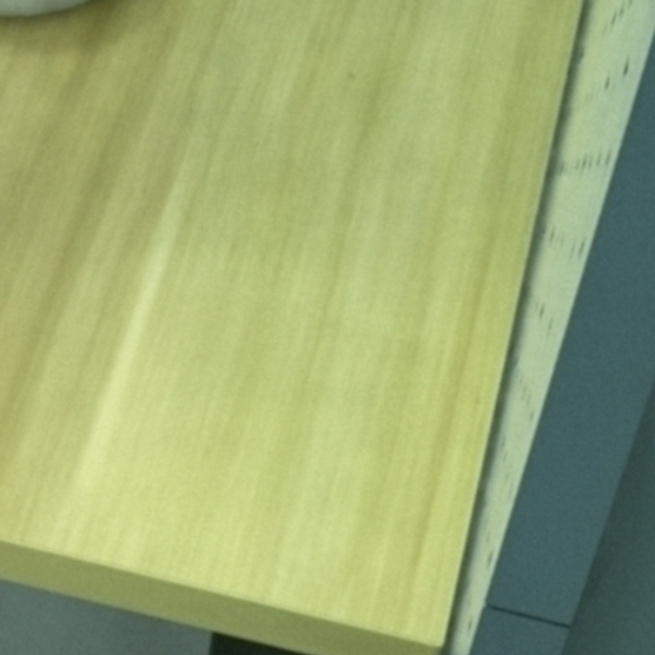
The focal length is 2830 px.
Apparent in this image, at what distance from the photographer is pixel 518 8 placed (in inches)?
32.78

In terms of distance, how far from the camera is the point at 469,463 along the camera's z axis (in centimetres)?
71.6

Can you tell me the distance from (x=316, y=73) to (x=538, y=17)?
0.073 m

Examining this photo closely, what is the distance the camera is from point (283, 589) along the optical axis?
2.243 feet

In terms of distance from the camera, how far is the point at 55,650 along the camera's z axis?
1447mm

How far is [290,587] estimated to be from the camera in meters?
0.685

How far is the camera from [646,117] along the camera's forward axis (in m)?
0.468

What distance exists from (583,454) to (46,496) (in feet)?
0.655

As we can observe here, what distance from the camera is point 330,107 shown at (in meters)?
0.796

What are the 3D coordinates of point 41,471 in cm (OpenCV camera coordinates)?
(-7.0, 3.6, 69.9)

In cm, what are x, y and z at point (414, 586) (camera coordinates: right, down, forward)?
(2.1, 6.2, 68.9)

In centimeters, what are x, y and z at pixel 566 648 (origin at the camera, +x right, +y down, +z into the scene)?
(4.8, 6.5, 58.1)

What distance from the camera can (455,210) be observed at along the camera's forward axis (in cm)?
77.5

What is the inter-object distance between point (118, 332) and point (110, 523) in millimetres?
62

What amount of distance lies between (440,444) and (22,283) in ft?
0.384

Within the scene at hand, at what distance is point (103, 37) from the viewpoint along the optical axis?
804mm
